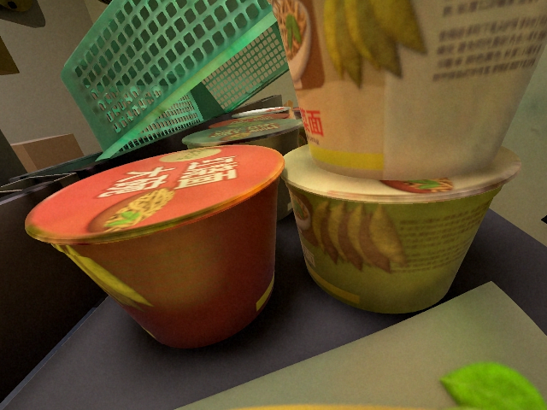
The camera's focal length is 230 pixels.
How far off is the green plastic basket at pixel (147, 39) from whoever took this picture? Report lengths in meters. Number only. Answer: 0.274
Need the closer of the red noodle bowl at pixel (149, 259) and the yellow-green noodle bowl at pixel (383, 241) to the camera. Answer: red noodle bowl
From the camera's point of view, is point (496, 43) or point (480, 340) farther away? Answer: point (480, 340)
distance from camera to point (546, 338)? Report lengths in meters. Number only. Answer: 0.096
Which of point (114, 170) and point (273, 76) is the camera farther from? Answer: point (273, 76)
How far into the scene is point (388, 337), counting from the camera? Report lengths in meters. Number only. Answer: 0.116
